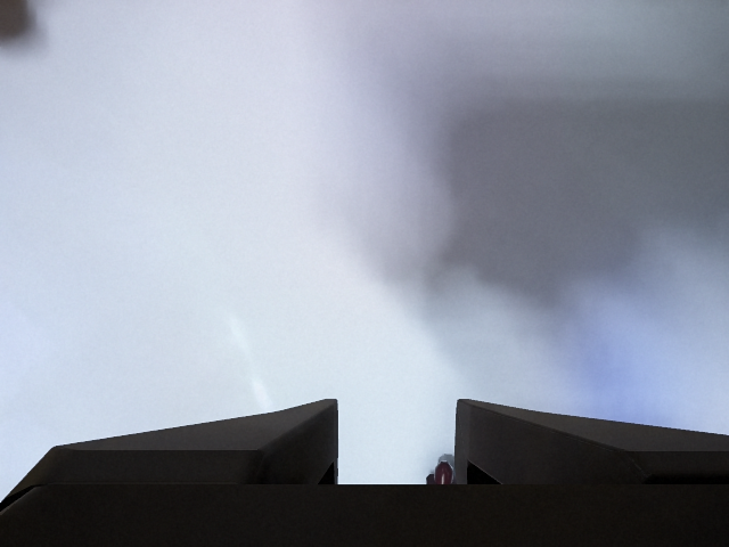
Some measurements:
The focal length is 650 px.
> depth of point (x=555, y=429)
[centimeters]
roughly 7.0 centimeters
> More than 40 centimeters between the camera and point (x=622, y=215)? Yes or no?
no
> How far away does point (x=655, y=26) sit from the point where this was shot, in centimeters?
roughly 16.1 centimeters
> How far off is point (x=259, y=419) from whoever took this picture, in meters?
roughly 0.080 meters
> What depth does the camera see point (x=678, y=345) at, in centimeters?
roughly 18.1 centimeters
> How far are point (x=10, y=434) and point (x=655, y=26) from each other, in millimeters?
roughly 207 millimeters
